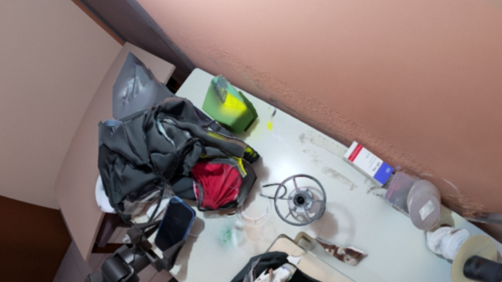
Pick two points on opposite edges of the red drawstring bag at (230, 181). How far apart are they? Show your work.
Actual size ≈ 15.3 cm
Edges: (193, 185), (255, 180)
Size in the image = sqrt((255 - 193)^2 + (185 - 180)^2) = 62 px
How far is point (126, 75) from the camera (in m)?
0.72
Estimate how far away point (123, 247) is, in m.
0.45
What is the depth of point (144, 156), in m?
0.49
